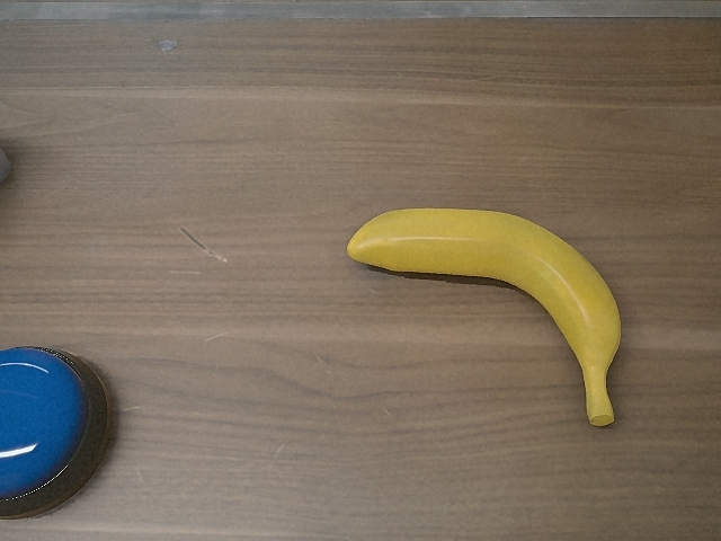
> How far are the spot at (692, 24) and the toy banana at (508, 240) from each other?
That's roughly 0.264 metres.
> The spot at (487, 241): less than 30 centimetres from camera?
No
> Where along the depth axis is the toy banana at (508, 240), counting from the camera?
Close to 0.397 metres.
